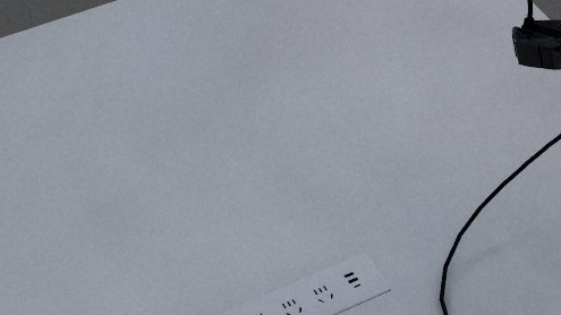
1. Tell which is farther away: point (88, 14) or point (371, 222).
point (88, 14)
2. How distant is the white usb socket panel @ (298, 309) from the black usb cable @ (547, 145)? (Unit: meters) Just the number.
0.34
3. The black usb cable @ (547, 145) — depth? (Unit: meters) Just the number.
1.51
